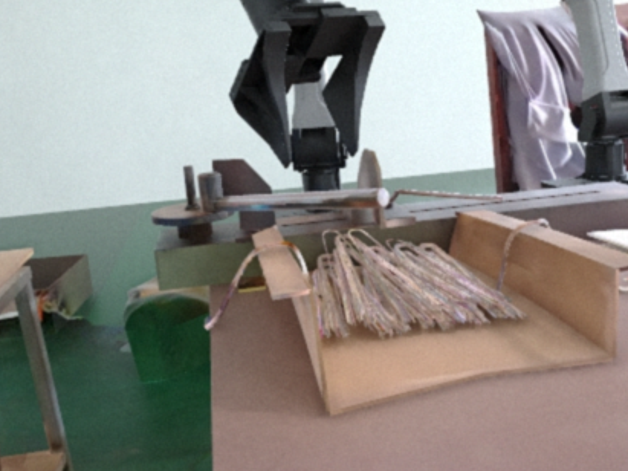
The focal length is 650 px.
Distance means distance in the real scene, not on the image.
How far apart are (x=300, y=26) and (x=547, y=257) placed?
0.292 metres

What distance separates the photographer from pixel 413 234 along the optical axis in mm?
744

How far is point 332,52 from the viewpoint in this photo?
1.924 ft

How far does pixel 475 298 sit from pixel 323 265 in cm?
18.1

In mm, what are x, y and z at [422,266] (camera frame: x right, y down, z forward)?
(110, 31, 663)

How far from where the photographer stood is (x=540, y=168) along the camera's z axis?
159.9cm

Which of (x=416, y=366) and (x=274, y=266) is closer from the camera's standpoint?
(x=416, y=366)

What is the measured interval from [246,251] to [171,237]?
98 mm

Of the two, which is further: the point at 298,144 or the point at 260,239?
the point at 298,144

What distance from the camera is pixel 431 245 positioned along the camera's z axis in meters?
0.719

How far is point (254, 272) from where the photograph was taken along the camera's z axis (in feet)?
2.375

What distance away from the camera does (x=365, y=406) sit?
436 mm

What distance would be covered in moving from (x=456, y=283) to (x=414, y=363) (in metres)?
0.136

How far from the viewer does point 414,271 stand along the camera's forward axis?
0.623m

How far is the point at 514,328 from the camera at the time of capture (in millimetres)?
536

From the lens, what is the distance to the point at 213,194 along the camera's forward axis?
0.712 meters

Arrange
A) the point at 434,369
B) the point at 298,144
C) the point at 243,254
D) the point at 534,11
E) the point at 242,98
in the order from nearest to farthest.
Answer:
the point at 434,369
the point at 242,98
the point at 243,254
the point at 298,144
the point at 534,11

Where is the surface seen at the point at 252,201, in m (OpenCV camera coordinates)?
(-0.062, -0.035, 0.652)

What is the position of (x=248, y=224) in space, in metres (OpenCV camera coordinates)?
(-0.076, -0.014, 0.750)

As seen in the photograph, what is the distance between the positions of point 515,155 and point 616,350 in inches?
47.94

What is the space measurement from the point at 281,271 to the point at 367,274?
18.9cm

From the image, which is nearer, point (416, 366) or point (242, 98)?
point (416, 366)

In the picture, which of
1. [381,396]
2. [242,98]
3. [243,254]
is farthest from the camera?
[243,254]
